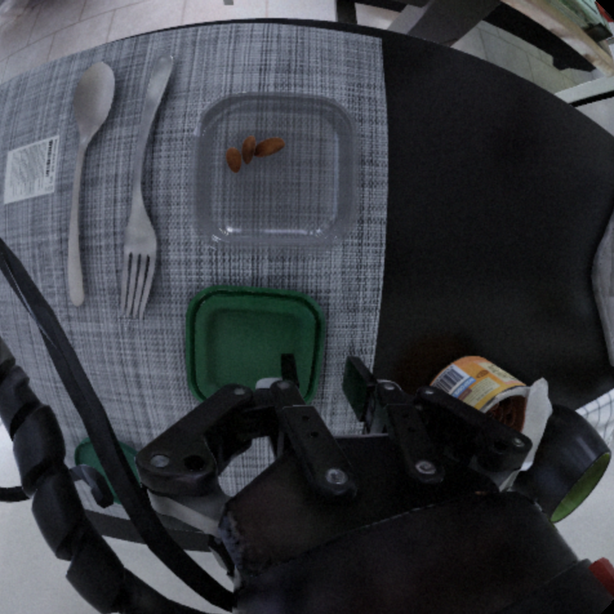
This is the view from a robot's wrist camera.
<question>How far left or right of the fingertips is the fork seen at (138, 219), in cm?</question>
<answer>About 10.9 centimetres to the left, I think.</answer>
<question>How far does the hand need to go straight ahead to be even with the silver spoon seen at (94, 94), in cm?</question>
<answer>Roughly 2.5 centimetres ahead of the tips.</answer>
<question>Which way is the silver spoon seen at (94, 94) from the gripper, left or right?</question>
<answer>That's left.</answer>
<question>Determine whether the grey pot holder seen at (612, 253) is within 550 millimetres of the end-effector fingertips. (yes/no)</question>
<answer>Yes</answer>
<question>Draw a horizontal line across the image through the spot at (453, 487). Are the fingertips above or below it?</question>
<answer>In the image, the fingertips are above the spot at (453, 487).</answer>
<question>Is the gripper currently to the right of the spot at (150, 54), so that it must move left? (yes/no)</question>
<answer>Yes</answer>
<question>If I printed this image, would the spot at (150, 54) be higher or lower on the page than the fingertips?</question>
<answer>In the image, the spot at (150, 54) appears higher than the fingertips.</answer>
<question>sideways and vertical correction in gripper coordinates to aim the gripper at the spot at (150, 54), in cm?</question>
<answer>You'd move 11.2 centimetres to the left and 21.4 centimetres up.</answer>
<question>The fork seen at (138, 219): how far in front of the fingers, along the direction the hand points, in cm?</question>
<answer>About 2.5 centimetres, forward only.</answer>
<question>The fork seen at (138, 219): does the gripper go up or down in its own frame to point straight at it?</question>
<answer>Move up.</answer>
